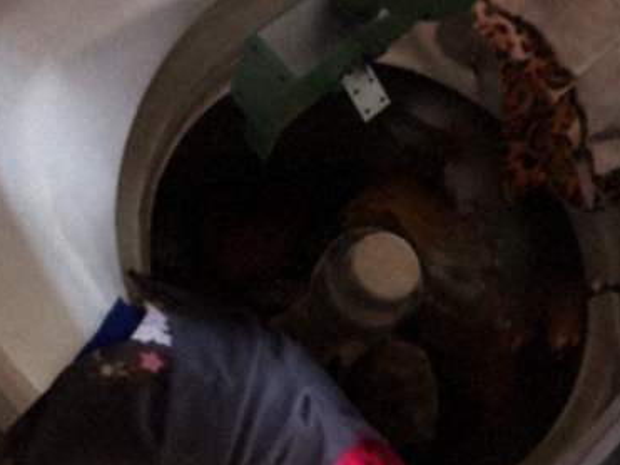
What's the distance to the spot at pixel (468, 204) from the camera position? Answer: 114.3 cm
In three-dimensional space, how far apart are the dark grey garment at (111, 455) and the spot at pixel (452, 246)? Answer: 86.0 cm
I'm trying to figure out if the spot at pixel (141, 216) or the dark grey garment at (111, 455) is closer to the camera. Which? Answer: the dark grey garment at (111, 455)
